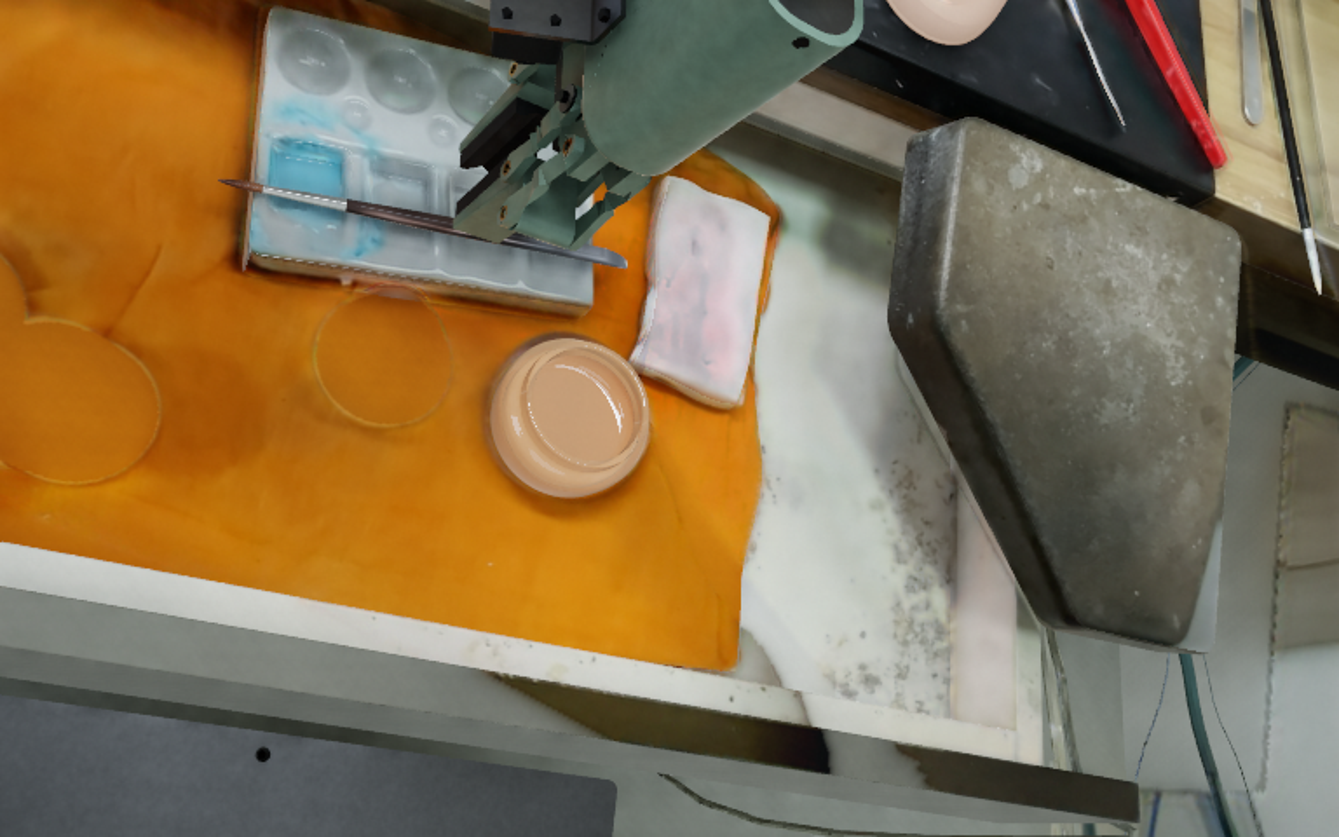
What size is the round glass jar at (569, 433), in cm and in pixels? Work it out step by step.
Physical span ≈ 7.4 cm
Endpoints: (569, 338), (569, 496)
Span in pixels = 496 − 338 = 158 px
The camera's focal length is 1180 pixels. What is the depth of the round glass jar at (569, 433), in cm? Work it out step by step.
Distance = focal length × physical span / span in pixels = 1180 × 7.4 / 158 = 55.3 cm
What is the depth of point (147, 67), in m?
0.54
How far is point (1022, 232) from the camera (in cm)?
54.4
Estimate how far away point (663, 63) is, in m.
0.36
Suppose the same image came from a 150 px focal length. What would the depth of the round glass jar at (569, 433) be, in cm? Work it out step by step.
Distance = focal length × physical span / span in pixels = 150 × 7.4 / 158 = 7.0 cm
